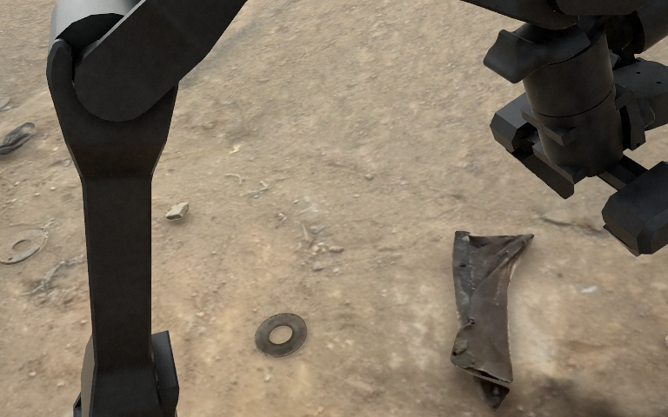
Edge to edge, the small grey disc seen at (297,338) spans 5.6 cm.
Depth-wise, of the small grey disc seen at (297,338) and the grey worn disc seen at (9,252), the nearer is the small grey disc.
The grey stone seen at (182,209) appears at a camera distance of 79.0 cm.
